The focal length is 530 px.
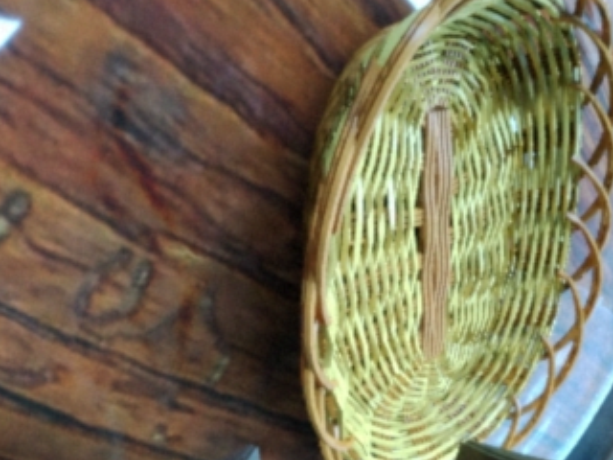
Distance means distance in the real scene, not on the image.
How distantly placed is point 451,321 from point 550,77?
4.17 inches

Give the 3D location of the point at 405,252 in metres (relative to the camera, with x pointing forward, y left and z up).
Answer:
(0.184, -0.035, -0.008)

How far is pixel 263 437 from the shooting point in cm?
19.4

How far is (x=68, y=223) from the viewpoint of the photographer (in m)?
0.128

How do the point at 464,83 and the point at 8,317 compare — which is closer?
the point at 8,317

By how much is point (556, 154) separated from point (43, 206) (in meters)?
0.183

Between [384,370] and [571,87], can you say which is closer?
[571,87]

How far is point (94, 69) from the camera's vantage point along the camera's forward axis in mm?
118

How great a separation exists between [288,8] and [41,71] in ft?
0.227

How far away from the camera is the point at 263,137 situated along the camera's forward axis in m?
0.150

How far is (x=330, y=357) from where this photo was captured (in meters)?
0.147

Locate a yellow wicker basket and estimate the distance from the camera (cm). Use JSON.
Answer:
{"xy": [341, 148], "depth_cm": 11.1}

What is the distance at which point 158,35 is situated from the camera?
12.4cm

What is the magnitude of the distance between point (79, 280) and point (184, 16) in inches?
2.97

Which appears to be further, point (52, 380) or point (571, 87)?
point (571, 87)

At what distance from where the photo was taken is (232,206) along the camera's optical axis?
15.3 cm

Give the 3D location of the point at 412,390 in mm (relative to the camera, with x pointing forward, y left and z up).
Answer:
(218, -45, -69)

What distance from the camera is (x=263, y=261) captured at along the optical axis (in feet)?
0.542
